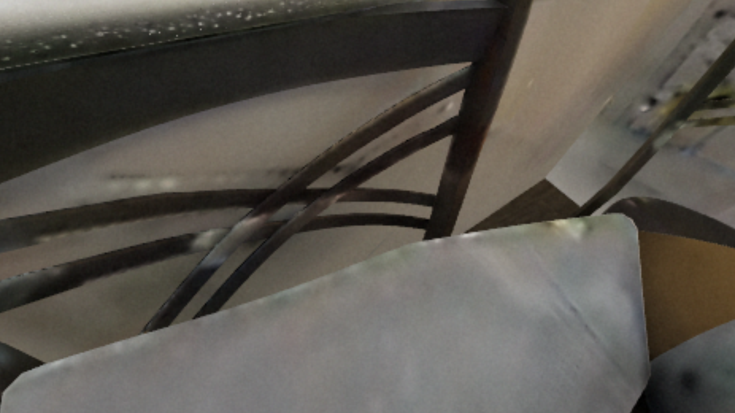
**Question:** Does the spot at pixel (370, 277) lie beyond 0.1 m of the camera?
**Answer:** yep

**Question:** Does the chair located at (7, 118) lie beyond 0.06 m of the camera?
**Answer:** yep

**Question:** Does the spot at pixel (286, 315) lie beyond 0.1 m of the camera?
**Answer:** yep

**Question:** Does the spot at pixel (678, 359) lie beyond 0.4 m of the camera?
**Answer:** nope

**Question:** Does the spot at pixel (315, 26) lie beyond 0.46 m of the camera?
**Answer:** nope

**Question:** Does the spot at pixel (459, 126) lie beyond 0.1 m of the camera?
**Answer:** yep

**Question:** what depth is the spot at pixel (634, 310) at
Answer in meters.
**Answer:** approximately 0.201 m

